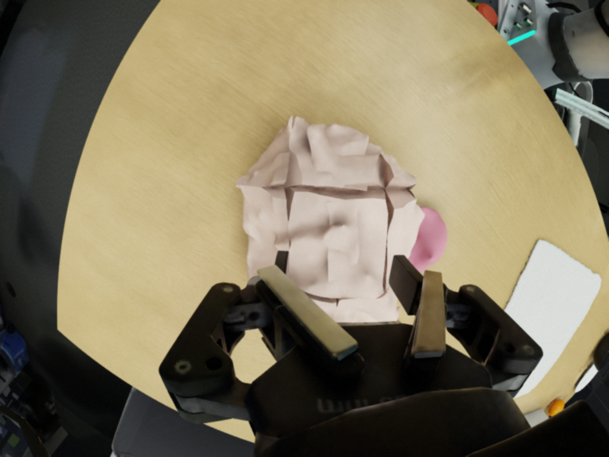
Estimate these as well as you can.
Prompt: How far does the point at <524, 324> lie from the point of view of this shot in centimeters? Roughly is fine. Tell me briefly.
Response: Estimated at 38 centimeters.

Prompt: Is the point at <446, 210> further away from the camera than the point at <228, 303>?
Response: yes

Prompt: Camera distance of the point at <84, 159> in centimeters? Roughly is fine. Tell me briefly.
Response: Looks like 28 centimeters.

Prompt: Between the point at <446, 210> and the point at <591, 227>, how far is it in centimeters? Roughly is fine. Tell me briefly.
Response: 41 centimeters or so.

